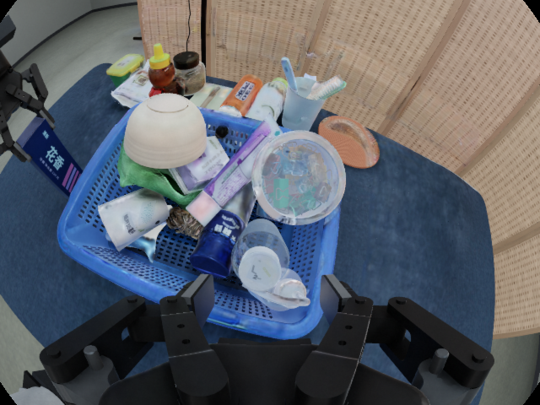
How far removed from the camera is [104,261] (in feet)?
0.638

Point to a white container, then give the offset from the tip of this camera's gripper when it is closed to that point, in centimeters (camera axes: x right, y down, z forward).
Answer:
(130, 224), offset (-17.9, -2.5, 11.8)

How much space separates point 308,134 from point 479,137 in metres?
1.119

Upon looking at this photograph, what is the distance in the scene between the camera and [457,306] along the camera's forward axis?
1.097 ft

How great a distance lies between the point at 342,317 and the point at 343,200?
359 mm

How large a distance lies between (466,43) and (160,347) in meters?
1.269

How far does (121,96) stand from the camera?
412 mm

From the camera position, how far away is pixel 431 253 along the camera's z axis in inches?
15.11

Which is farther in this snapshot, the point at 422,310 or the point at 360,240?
the point at 360,240

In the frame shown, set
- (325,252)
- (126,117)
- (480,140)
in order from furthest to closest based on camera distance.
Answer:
1. (480,140)
2. (126,117)
3. (325,252)

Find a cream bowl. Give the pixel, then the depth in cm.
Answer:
(172, 124), 22.3 cm

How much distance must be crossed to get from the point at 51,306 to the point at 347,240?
1.771ft

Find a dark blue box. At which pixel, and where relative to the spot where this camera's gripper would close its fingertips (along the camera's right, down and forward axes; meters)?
(63,164), offset (-0.325, -0.114, 0.112)

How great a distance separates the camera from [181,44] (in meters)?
0.958

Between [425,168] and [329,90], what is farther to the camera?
[425,168]

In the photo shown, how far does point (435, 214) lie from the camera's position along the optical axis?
43.3 centimetres

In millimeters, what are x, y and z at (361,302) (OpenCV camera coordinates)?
(39, 43, 84)

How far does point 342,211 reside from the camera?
393 millimetres

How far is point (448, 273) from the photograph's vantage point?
1.207ft

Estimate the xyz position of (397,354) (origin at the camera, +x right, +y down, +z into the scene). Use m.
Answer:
(0.054, 0.064, 0.067)
